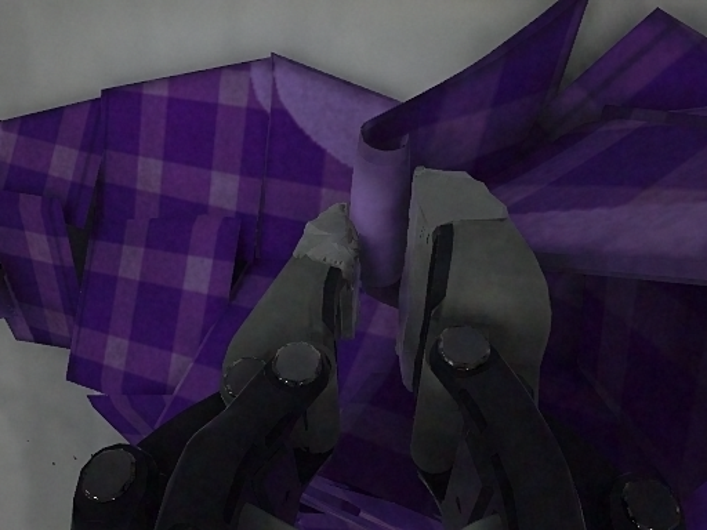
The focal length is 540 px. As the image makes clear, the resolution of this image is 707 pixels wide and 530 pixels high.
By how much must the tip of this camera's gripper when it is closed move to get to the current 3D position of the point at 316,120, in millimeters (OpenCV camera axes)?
(-21, -41, 64)

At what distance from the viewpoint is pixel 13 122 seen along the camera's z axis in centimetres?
25.8

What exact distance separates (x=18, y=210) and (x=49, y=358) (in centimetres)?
10.2

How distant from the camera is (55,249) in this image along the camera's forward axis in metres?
0.247

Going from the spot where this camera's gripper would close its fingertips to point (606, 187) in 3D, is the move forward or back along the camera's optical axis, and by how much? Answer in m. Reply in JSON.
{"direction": "back", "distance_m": 0.024}

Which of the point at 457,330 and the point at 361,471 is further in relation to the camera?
the point at 361,471

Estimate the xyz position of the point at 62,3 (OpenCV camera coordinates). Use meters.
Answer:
(-0.132, -0.119, 0.244)

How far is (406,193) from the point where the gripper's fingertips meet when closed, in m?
0.020

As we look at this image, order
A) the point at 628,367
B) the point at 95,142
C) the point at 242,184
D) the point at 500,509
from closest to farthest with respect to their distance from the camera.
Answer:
the point at 500,509, the point at 628,367, the point at 242,184, the point at 95,142

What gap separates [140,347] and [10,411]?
0.177 m

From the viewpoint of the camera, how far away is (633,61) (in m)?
0.145

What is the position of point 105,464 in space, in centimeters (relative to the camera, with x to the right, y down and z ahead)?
(-3.8, 3.0, 8.2)

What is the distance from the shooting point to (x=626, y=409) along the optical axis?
5.77 inches

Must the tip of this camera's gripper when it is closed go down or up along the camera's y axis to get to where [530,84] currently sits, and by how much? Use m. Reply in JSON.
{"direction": "up", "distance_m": 0.037}

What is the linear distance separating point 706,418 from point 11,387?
363 millimetres

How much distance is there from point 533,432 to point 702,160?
0.064m

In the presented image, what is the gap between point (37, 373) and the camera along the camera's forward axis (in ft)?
1.042

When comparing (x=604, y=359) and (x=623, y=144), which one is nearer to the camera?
(x=623, y=144)

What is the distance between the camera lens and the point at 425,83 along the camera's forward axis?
0.599 ft

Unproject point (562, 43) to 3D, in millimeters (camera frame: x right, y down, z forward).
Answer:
(57, -61, 147)

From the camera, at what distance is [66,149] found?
9.67 inches

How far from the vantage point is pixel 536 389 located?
9.2cm

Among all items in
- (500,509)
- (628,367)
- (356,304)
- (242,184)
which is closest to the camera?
(500,509)

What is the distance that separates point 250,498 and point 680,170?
0.306ft

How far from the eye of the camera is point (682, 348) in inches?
4.74

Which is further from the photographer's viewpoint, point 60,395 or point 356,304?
point 60,395

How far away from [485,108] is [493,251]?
0.064 metres
